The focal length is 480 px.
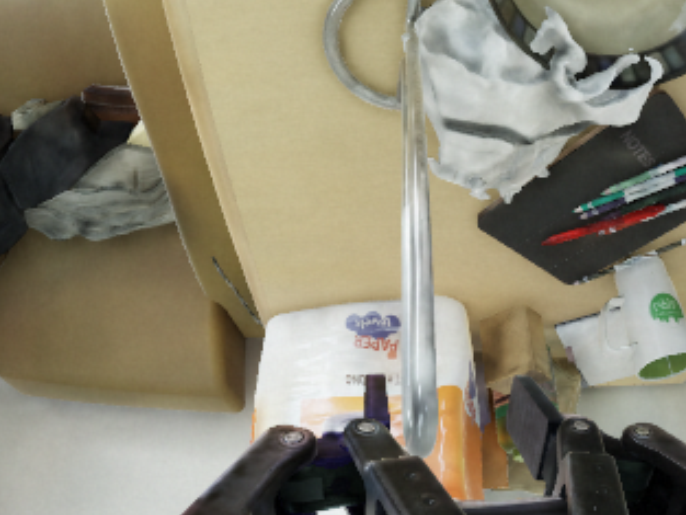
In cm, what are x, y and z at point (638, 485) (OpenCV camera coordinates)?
(8.1, 6.1, 10.1)

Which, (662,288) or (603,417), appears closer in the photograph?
(662,288)

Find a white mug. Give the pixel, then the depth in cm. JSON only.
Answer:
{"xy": [667, 351], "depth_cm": 44.4}

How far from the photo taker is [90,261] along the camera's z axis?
2.915ft

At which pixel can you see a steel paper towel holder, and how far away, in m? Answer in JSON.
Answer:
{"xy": [415, 187], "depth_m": 0.220}

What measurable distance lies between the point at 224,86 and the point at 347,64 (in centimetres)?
11.0

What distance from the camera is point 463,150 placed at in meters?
0.373

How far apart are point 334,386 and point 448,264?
213mm

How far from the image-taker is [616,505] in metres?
0.072

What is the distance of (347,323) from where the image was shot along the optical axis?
64.3 centimetres

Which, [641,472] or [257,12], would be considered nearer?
[641,472]

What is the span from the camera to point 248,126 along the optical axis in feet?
1.424

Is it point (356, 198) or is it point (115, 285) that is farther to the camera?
point (115, 285)

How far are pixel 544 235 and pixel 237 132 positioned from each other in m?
0.349

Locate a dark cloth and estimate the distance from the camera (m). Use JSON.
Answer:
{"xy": [75, 145], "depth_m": 0.717}

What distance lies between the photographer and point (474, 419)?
640mm

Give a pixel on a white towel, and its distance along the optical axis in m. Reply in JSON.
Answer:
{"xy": [538, 112], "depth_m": 0.324}

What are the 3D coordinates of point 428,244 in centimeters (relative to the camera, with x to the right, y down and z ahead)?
(3.6, -0.6, 19.9)

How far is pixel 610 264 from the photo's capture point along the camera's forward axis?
0.538m

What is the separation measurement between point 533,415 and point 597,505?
0.201ft

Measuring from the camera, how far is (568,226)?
0.494 metres
